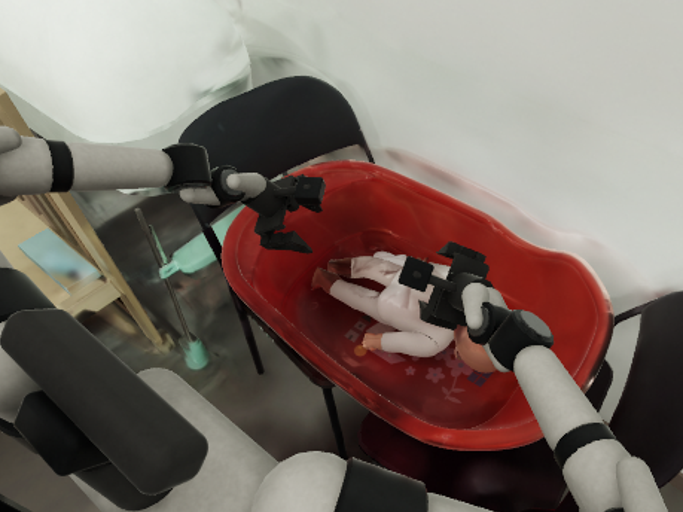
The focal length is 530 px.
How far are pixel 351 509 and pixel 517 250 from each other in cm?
81.8

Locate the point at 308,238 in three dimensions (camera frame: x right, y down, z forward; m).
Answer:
(-0.069, -0.040, 1.245)

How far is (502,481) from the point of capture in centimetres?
94.5

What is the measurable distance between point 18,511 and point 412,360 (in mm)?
797

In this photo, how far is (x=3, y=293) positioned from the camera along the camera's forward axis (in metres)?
0.47

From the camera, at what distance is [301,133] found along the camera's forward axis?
1237 millimetres

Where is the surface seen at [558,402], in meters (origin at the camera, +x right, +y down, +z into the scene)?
(0.228, 0.154, 0.527)

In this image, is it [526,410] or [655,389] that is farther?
[526,410]

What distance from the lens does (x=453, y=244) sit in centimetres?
79.9

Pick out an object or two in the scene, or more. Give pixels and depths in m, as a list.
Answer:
- chair (659, 393): 0.720 m

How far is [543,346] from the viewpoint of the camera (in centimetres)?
60.3

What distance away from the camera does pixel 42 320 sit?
0.41 m

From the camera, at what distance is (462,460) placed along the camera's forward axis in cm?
97.9

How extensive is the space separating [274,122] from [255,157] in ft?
0.29

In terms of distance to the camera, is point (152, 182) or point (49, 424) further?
point (152, 182)

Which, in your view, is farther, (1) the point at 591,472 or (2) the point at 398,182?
(2) the point at 398,182

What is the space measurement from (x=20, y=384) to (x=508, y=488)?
80.2cm

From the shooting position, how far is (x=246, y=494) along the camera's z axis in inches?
17.72
